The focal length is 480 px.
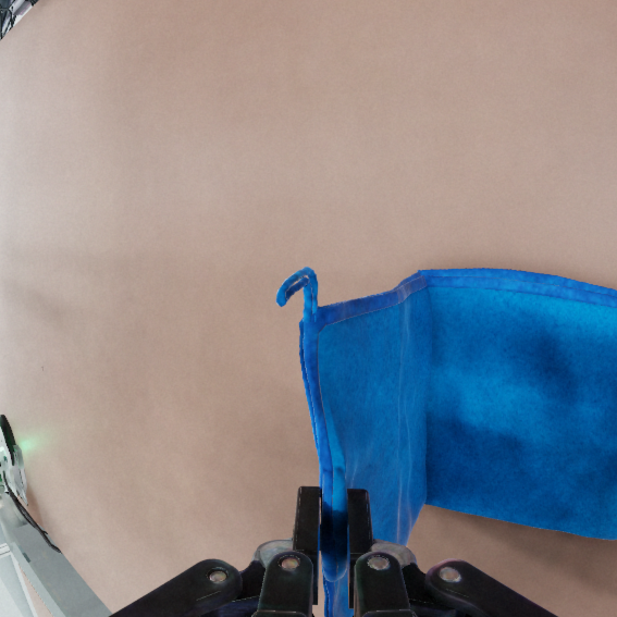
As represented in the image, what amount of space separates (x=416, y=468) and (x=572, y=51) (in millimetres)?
260

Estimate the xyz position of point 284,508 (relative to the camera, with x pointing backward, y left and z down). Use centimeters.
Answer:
(-39.8, 2.2, 17.5)

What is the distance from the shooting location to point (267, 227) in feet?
1.211

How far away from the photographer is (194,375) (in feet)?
1.496

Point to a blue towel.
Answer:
[546, 375]

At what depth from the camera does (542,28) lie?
8.58 inches

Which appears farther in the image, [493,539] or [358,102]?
[358,102]

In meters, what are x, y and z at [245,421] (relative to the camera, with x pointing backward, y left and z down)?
(-0.415, 0.056, 0.099)

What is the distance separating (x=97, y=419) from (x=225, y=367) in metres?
0.328

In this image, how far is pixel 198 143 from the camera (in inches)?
16.24

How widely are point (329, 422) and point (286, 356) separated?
0.706ft

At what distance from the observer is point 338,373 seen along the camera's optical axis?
167mm

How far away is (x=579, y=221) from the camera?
8.82 inches

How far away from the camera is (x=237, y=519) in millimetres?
446

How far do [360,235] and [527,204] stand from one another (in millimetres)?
112

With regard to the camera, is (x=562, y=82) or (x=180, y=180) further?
(x=180, y=180)

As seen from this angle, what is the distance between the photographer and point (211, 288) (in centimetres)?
42.1

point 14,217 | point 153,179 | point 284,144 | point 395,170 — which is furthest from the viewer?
point 14,217
